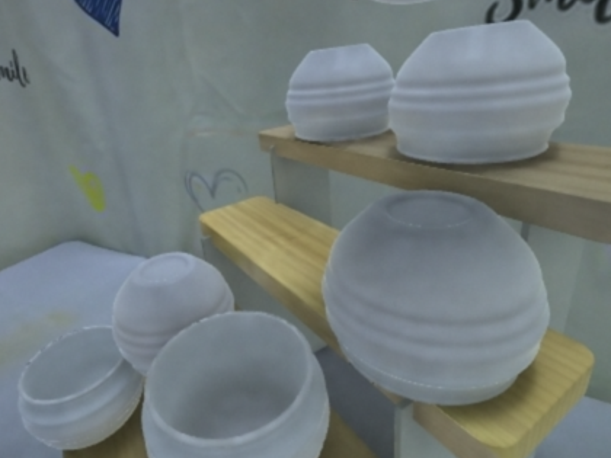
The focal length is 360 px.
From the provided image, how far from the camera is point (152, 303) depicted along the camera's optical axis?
0.503 ft

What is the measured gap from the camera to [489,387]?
100 millimetres

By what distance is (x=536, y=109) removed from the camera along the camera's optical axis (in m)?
0.123

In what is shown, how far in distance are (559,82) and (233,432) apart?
16.5cm

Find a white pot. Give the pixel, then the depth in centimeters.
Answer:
[88, 361], 21.0 centimeters

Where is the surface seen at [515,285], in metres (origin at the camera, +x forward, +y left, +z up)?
(0.091, -0.048, -0.013)

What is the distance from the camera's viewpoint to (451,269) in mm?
90

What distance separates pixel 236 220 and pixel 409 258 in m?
0.148

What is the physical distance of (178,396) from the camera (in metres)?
0.131

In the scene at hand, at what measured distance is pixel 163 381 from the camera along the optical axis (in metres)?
0.121

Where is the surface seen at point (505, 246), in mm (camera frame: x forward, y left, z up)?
(95, -48, -4)

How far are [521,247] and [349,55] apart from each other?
123mm

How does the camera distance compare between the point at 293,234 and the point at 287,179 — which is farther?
the point at 287,179

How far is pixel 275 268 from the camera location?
16.9cm

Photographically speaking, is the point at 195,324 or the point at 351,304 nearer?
the point at 351,304

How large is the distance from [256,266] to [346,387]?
0.513 ft

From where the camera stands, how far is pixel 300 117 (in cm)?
18.9

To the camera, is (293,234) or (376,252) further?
(293,234)
